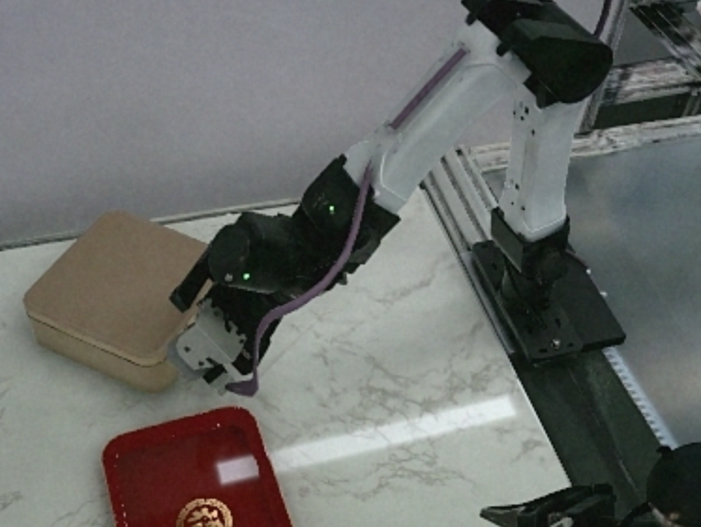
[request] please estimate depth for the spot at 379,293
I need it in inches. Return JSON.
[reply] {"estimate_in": 45.6}
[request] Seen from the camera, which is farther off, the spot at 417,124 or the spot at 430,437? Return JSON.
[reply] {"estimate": "spot at 430,437"}
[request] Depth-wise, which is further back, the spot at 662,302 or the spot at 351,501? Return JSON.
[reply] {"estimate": "spot at 662,302"}
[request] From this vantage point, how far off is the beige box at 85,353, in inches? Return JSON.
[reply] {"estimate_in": 40.7}
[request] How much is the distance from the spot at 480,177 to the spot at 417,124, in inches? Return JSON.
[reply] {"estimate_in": 20.5}
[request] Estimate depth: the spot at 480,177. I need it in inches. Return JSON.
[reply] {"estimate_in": 52.0}
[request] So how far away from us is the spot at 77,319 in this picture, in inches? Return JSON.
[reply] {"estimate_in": 40.1}
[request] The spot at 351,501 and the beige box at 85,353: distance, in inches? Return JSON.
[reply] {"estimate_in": 13.7}
